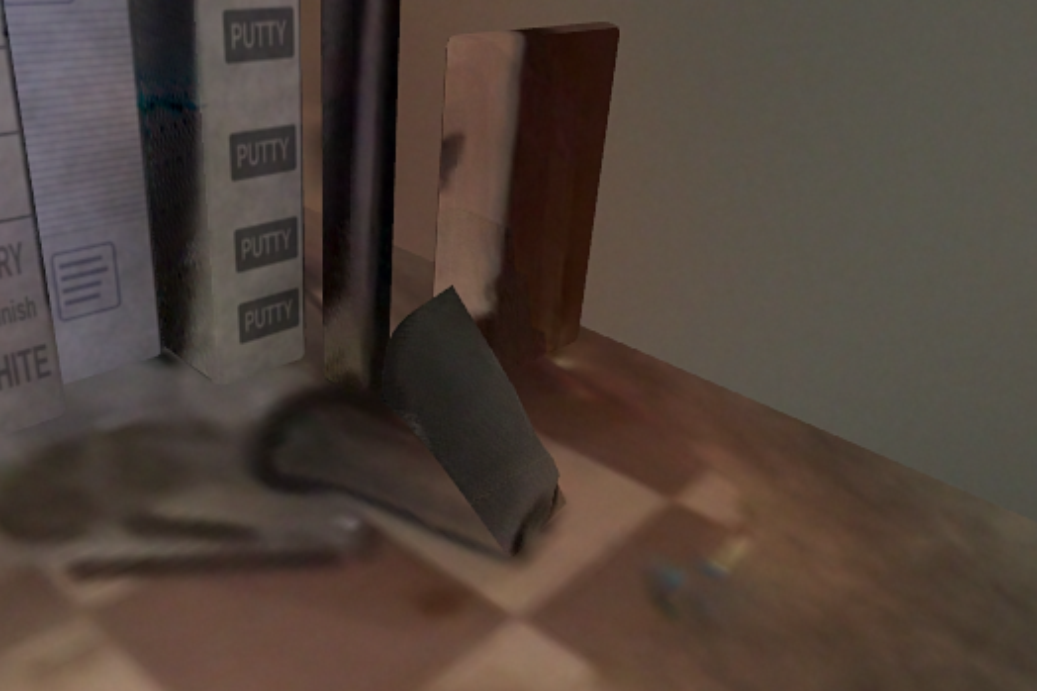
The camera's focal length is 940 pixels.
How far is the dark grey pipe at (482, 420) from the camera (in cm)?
98.7
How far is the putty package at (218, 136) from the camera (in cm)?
128.5
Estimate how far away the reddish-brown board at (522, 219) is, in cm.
137.4
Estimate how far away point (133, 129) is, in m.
1.257
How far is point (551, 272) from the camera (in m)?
1.429
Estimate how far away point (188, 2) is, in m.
1.114
